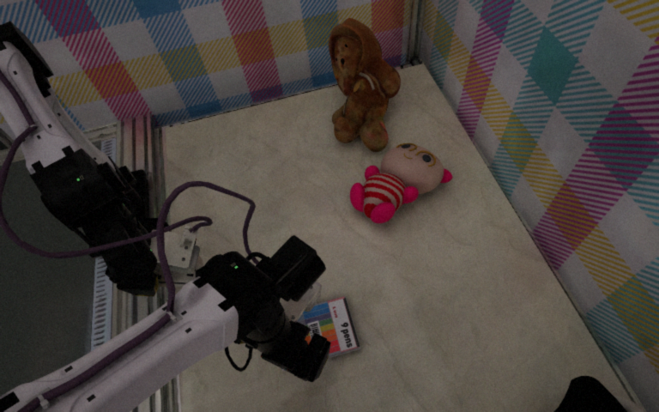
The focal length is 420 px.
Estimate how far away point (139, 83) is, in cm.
104.1
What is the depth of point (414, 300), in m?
0.773
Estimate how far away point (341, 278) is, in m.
0.810
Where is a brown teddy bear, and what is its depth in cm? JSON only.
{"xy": [351, 69], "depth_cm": 91.5}
